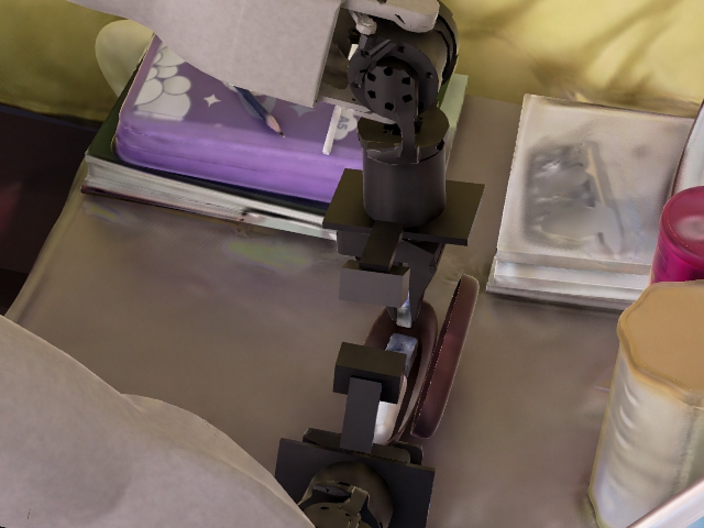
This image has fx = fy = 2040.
Camera-wise, pixel (388, 352) or the white rectangular slab seen at (518, 273), which is closer?
=> Looking at pixel (388, 352) and the white rectangular slab seen at (518, 273), what sits nearer the lens is pixel (388, 352).
Check: the white book seen at (570, 299) nearer than 400cm to camera? Yes or no?
=> Yes.
Which is the closer of the two, pixel (693, 525) or pixel (105, 180)?
=> Looking at pixel (693, 525) and pixel (105, 180), the camera sits closer to pixel (693, 525).
How far is pixel (174, 418) from me, looking through this camera? Report lengths in cm. No need to be exact.
=> The estimated depth of pixel (174, 418) from the camera is 114cm.
Check: pixel (431, 142) nearer than 200cm to camera? Yes or no?
=> Yes.
